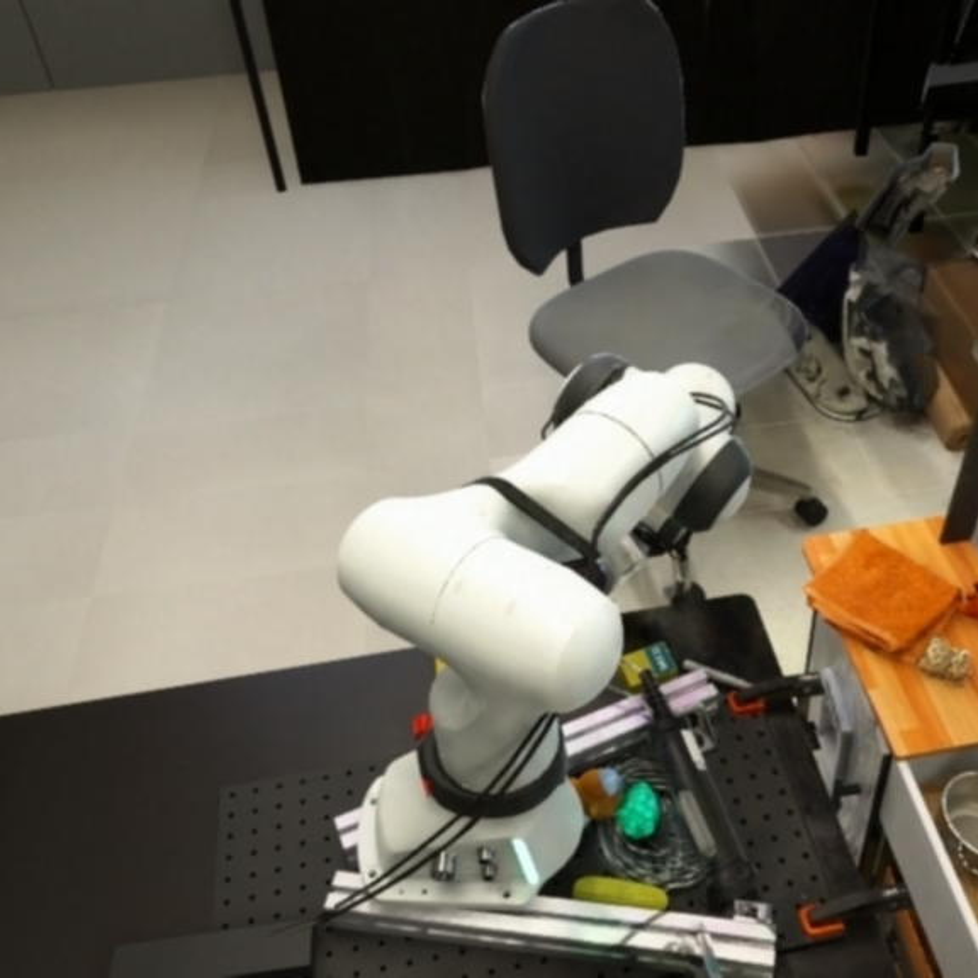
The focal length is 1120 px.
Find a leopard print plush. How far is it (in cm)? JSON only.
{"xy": [948, 666], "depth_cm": 147.4}
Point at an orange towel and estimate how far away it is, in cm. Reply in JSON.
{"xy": [897, 613], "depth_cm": 154.5}
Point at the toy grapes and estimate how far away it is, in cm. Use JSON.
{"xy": [640, 807], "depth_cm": 113.5}
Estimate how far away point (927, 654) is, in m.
1.479
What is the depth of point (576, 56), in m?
2.151
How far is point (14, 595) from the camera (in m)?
2.472
